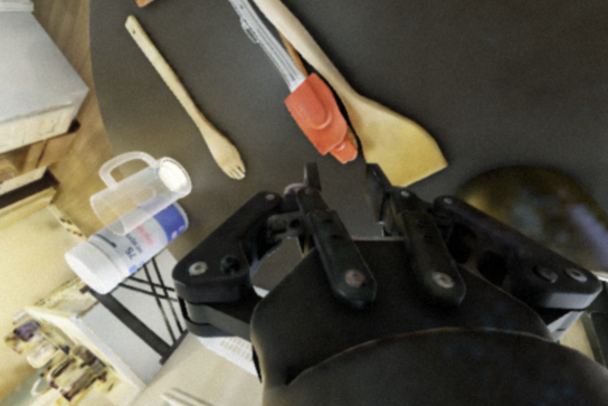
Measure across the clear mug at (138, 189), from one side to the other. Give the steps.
Real size ~ 12.1 cm
Edges: (117, 156), (154, 214)
Size in pixels = sqrt((154 - 117)**2 + (214 - 156)**2) = 69 px
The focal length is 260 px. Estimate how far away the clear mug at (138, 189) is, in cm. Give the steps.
Depth = focal length * real size / size in pixels = 260 * 12.1 / 69 = 45.6 cm
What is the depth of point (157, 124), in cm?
51.4
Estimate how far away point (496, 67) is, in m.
0.247
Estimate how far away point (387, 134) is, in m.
0.316
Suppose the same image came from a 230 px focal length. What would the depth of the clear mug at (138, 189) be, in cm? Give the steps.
Depth = focal length * real size / size in pixels = 230 * 12.1 / 69 = 40.3 cm
